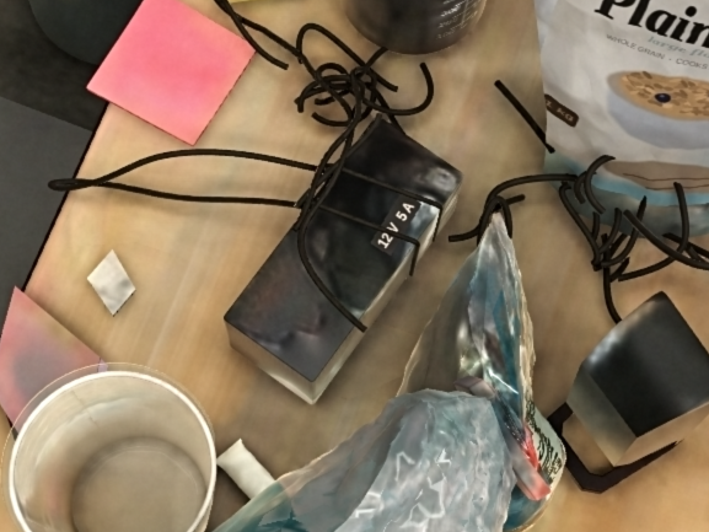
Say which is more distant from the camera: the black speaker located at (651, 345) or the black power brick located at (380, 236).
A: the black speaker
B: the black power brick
B
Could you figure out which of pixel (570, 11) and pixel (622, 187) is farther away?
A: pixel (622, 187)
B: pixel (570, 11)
A
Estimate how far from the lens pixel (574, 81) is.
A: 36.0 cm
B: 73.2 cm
B
